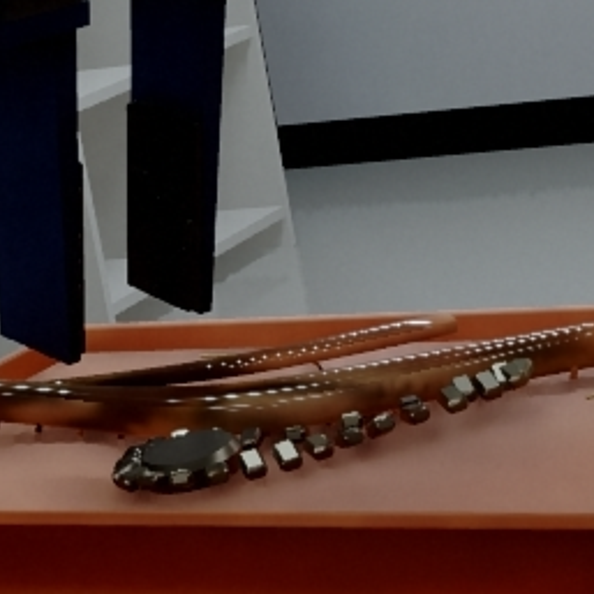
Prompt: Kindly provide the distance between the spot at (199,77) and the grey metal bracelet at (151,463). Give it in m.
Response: 0.10

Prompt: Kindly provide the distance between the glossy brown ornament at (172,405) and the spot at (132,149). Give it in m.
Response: 0.07

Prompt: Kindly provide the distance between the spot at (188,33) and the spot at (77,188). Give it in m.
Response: 0.05

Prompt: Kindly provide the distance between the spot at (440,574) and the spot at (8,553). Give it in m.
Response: 0.12

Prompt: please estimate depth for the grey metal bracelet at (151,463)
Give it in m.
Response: 0.63

